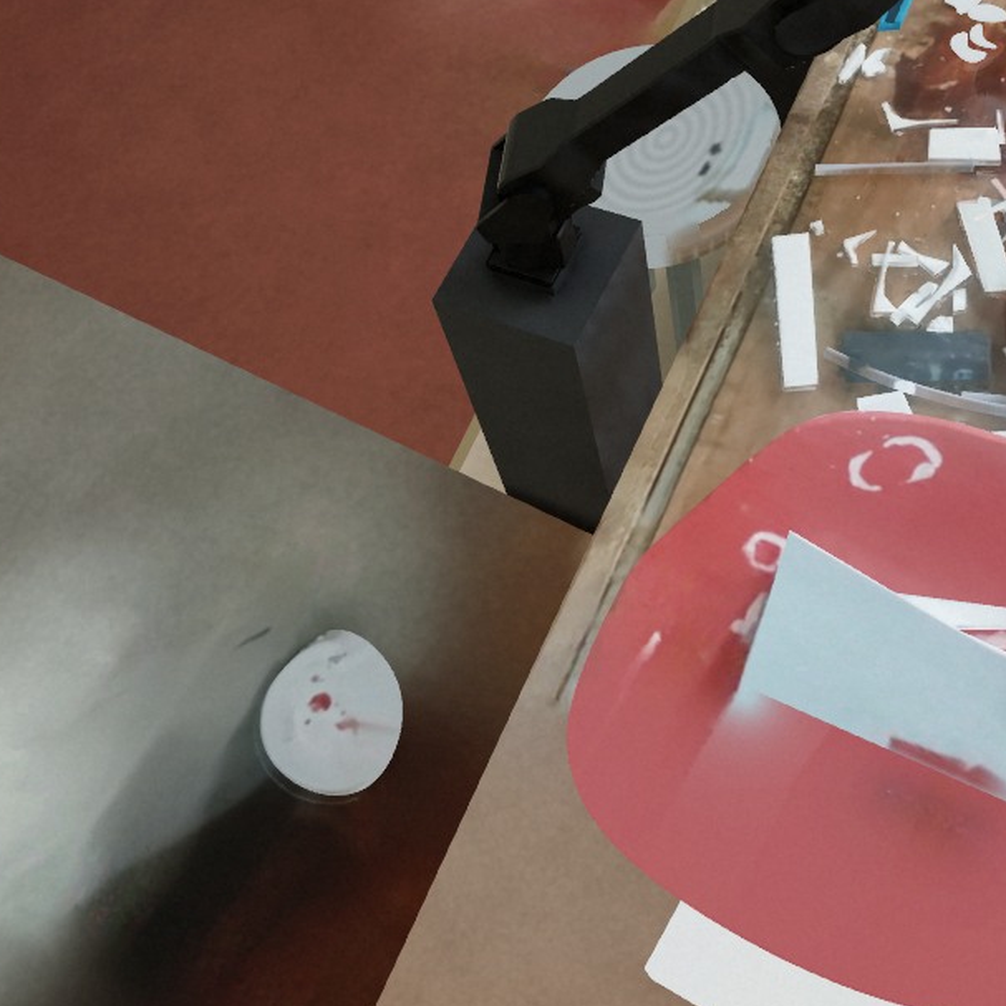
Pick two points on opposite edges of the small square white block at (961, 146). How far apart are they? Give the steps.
Actual size ≈ 5.8 cm
Opposite edges: (928, 146), (998, 146)
Apparent size = 998 - 928 = 70 px
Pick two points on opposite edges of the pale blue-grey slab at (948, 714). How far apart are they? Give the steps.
Actual size ≈ 9.0 cm
Opposite edges: (926, 766), (981, 641)
Apparent size = sqrt((981 - 926)^2 + (766 - 641)^2) = 137 px
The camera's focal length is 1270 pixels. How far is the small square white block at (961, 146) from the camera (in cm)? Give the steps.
Distance from the camera = focal length * actual size / apparent size = 1270 * 5.8 / 70 = 105.2 cm
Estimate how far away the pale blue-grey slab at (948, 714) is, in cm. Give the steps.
Distance from the camera = focal length * actual size / apparent size = 1270 * 9.0 / 137 = 83.4 cm
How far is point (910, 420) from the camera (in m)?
0.917
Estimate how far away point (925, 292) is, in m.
1.037
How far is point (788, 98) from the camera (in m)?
1.584
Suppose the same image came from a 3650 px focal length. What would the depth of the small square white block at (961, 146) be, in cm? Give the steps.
Distance from the camera = focal length * actual size / apparent size = 3650 * 5.8 / 70 = 302.4 cm
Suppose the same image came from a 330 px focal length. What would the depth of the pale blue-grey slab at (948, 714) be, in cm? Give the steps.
Distance from the camera = focal length * actual size / apparent size = 330 * 9.0 / 137 = 21.7 cm
